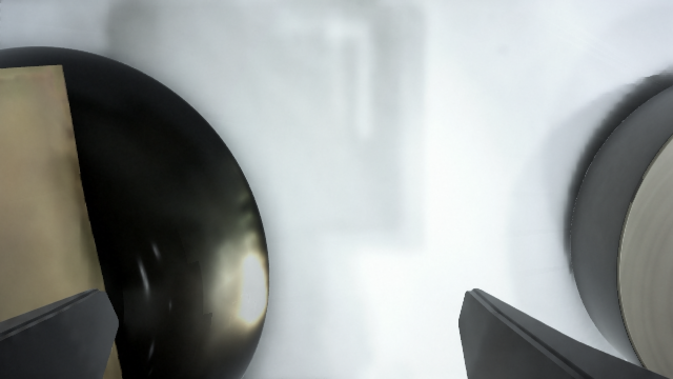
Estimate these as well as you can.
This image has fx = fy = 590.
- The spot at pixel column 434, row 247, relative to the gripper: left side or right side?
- right
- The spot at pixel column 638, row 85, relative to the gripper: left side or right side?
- right
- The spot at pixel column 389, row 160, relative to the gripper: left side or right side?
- right
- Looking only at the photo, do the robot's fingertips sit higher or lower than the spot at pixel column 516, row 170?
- lower
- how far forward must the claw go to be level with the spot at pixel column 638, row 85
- 14.6 cm
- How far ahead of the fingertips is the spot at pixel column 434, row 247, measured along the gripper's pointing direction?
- 10.5 cm
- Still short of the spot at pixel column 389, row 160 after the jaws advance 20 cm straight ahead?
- nope
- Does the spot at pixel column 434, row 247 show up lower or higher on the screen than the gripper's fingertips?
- higher
